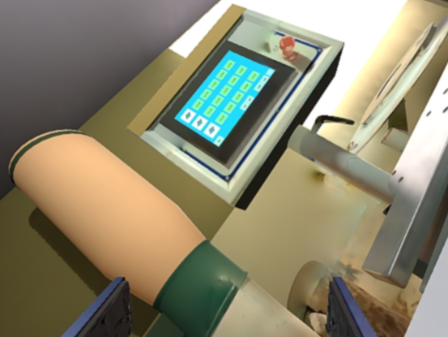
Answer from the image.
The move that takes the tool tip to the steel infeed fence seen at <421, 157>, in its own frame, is 238 mm to the right, 30 mm up and 199 mm forward.
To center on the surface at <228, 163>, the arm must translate left.
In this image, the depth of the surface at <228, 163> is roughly 436 mm.
